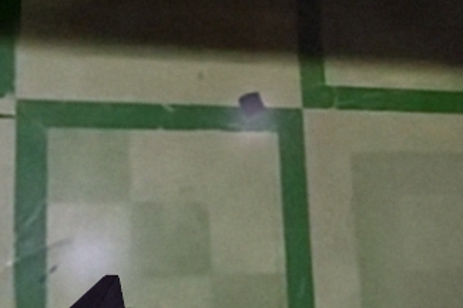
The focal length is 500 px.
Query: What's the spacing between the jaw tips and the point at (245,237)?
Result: 40.5 cm.
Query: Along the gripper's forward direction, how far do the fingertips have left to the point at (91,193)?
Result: 32.9 cm.
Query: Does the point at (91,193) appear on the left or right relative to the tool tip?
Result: Left.
